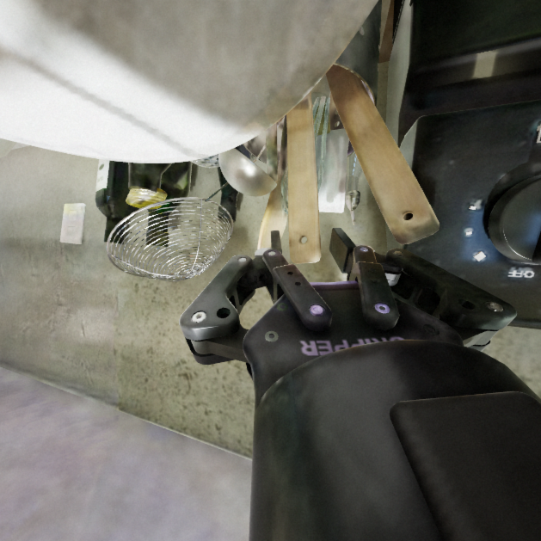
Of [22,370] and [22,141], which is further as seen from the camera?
[22,370]

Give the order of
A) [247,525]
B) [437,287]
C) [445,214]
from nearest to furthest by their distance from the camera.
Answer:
1. [437,287]
2. [445,214]
3. [247,525]

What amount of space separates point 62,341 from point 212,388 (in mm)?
390

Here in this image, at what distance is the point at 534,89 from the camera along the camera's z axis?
0.495 ft

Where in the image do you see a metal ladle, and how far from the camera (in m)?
[246,172], 0.152 m

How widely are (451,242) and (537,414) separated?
0.15m

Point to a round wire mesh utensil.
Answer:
(191, 272)

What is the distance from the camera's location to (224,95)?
0.07 meters

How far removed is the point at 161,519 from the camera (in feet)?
0.71

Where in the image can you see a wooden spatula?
[305,176]

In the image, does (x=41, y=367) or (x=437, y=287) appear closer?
(x=437, y=287)

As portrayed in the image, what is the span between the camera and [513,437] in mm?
26

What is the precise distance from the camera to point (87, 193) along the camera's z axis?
1.452ft

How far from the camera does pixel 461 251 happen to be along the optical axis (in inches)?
5.46

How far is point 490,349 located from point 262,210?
33.3cm

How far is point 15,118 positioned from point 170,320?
0.32 metres

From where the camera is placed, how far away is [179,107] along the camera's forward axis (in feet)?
0.26

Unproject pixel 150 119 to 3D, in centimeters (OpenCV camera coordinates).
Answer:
(-5.2, -6.6, 8.6)

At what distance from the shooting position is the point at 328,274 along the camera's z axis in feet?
0.91

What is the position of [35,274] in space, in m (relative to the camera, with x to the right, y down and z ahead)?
(-0.578, 0.011, 0.482)
